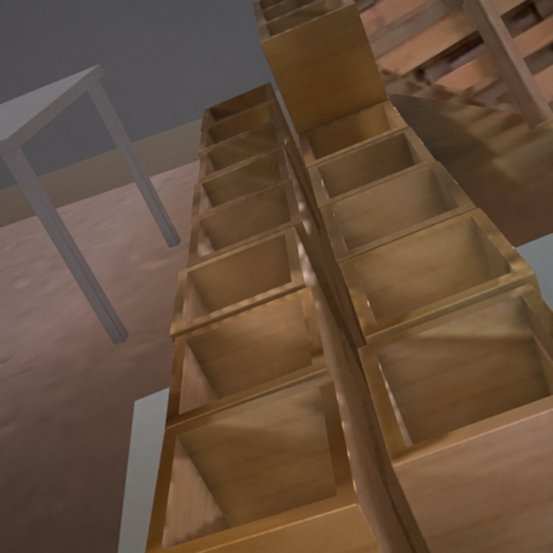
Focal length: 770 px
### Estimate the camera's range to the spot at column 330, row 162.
60.3 cm

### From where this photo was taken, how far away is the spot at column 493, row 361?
37.2 cm

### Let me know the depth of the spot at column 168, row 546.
31.3 cm

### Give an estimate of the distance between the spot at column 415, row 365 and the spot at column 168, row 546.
14.1 cm

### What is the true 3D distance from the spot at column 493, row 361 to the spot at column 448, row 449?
9.2 cm

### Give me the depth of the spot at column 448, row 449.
29.3 cm

